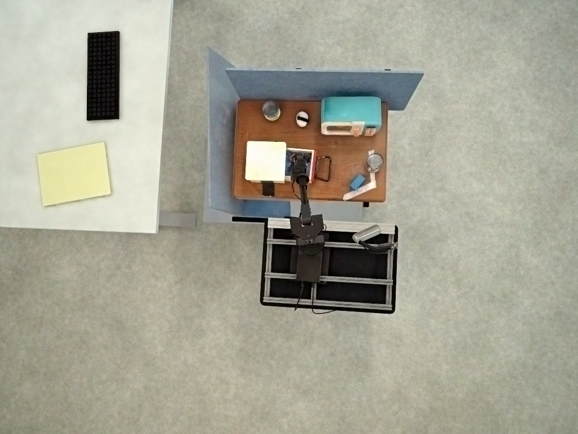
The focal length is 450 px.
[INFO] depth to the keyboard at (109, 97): 1.77 metres
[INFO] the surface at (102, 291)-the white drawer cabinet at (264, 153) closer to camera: The white drawer cabinet at (264, 153)
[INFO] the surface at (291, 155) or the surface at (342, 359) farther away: The surface at (342, 359)
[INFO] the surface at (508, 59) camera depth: 2.39 metres
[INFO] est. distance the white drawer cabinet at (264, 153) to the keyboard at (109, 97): 0.67 metres
